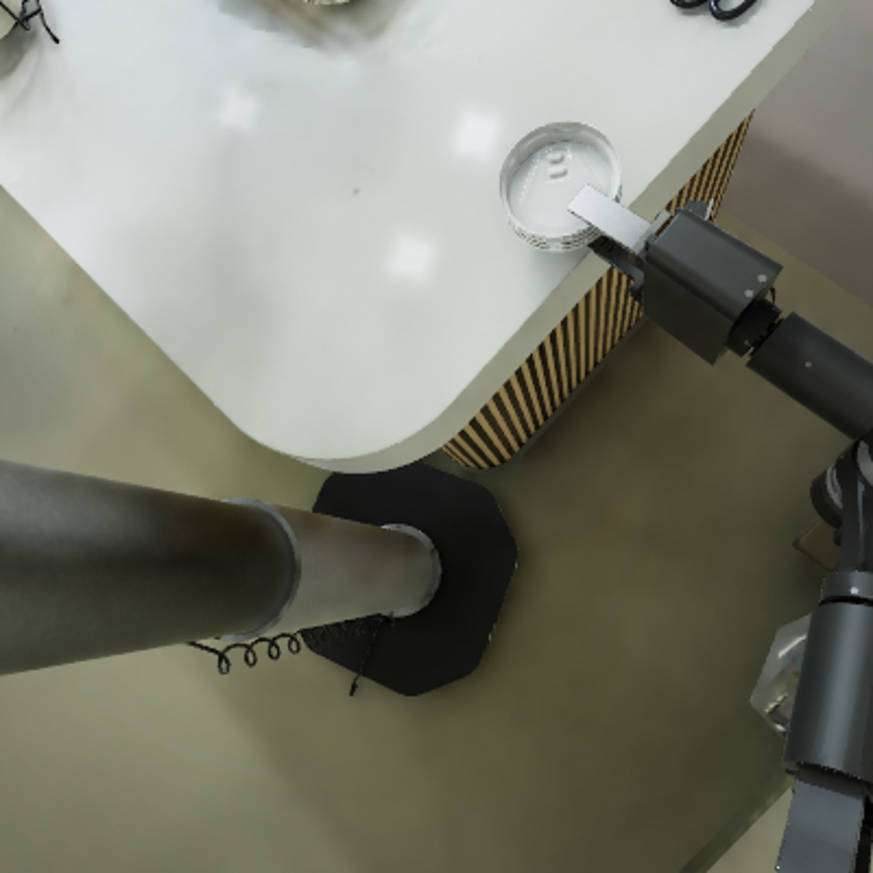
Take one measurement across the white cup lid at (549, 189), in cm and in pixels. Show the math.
Actual size ≈ 9.3 cm
Endpoints: (515, 224), (604, 135)
Apparent size = √((604 − 515)² + (224 − 135)²) = 126 px
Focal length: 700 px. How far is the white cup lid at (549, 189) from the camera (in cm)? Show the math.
Depth = focal length × actual size / apparent size = 700 × 9.3 / 126 = 51.7 cm
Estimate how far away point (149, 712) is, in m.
1.77
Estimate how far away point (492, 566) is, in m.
1.57
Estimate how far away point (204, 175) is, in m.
0.73
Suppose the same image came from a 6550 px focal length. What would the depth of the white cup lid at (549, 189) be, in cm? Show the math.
Depth = focal length × actual size / apparent size = 6550 × 9.3 / 126 = 483.5 cm
